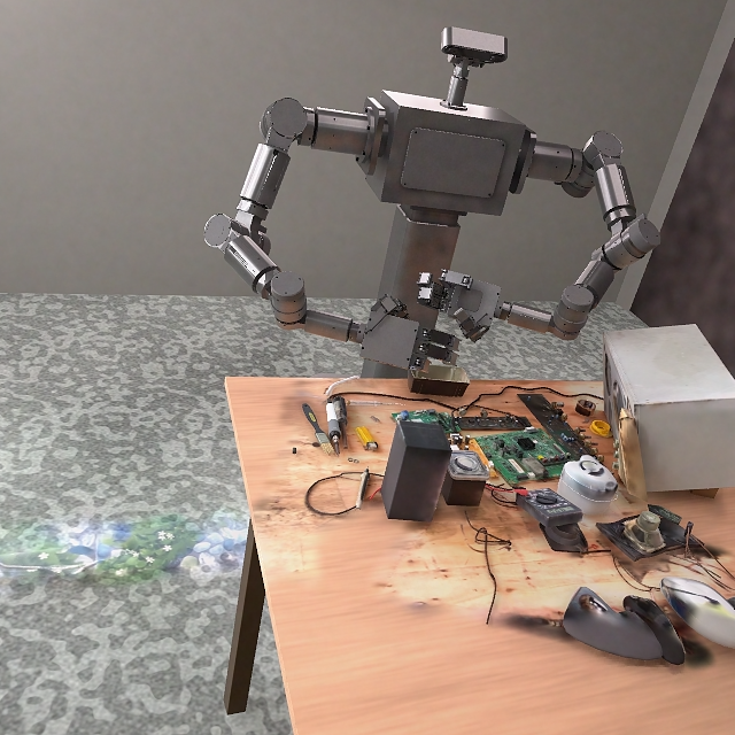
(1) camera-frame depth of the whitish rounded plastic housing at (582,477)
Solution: 4.8 ft.
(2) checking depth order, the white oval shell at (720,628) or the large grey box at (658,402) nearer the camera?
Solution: The white oval shell.
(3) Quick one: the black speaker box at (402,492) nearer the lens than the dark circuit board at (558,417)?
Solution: Yes.
